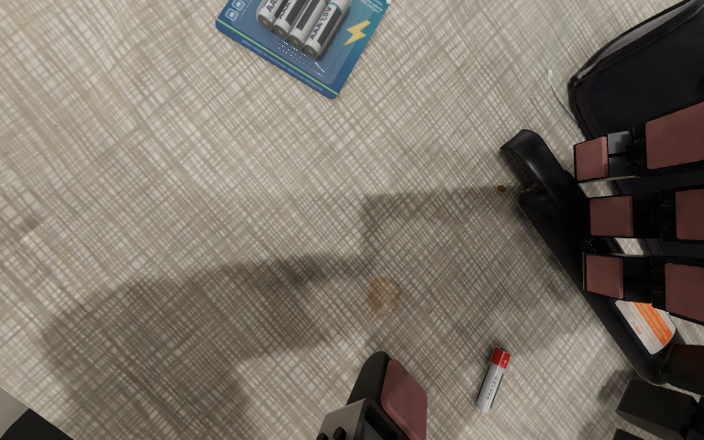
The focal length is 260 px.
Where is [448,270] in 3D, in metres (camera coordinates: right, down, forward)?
(0.069, 0.036, 0.183)

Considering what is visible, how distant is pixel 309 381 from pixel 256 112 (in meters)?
0.18

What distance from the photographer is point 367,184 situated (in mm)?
174

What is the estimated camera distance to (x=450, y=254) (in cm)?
18.3

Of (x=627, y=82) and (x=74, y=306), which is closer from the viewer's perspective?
(x=74, y=306)

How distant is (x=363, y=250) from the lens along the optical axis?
173 mm

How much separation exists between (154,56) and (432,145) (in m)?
0.18

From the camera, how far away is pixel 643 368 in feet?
0.64

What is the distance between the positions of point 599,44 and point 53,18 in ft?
1.24

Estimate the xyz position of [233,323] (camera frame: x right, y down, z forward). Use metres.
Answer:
(-0.074, 0.064, 0.158)

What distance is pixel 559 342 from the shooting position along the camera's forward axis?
0.646 feet

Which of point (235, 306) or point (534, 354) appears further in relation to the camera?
point (534, 354)

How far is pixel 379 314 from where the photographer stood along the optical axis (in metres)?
0.17

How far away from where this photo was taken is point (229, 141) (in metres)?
0.16

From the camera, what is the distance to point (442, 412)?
0.591 feet

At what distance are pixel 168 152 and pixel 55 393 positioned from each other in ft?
0.49

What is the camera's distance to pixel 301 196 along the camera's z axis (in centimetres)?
16.6

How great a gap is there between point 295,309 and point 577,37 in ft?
0.98

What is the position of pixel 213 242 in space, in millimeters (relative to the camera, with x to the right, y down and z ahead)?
(-85, 14, 157)

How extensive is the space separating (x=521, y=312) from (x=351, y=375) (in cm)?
13.4

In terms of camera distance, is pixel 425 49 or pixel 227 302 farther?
pixel 425 49
